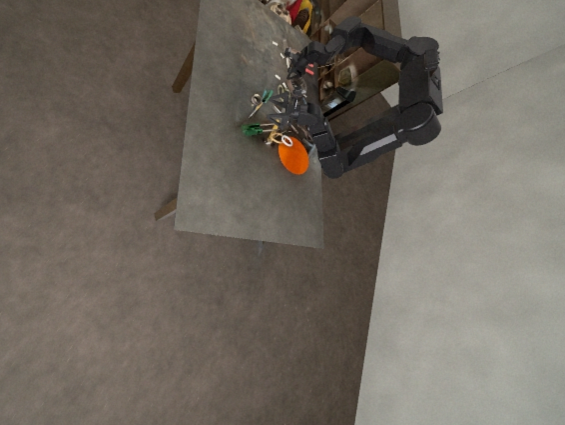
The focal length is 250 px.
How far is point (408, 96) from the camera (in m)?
1.001
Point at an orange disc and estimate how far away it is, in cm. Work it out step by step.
Pixel: (298, 159)
Edge pixels: (287, 145), (304, 172)
Apparent size = sqrt((304 - 287)**2 + (172 - 145)**2) = 32 px
Actual size ~ 16.2 cm
Distance = focal length * actual size / apparent size = 250 * 16.2 / 32 = 126.6 cm
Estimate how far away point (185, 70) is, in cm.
159.1
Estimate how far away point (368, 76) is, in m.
1.869
